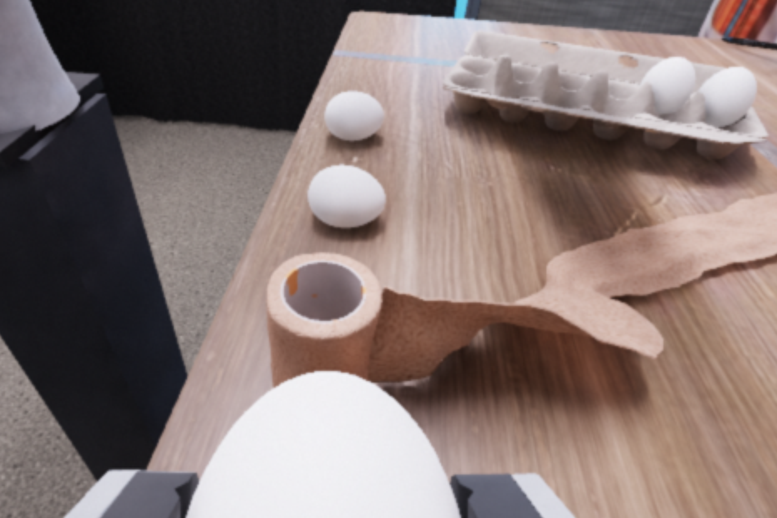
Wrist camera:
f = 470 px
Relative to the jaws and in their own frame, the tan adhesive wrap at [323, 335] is 0.2 cm left, 1.0 cm up and 9.2 cm forward.
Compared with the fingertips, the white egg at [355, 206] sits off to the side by 1.8 cm right.
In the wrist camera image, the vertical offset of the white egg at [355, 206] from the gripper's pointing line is 6.4 cm up.
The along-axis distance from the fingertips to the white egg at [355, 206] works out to 23.7 cm.
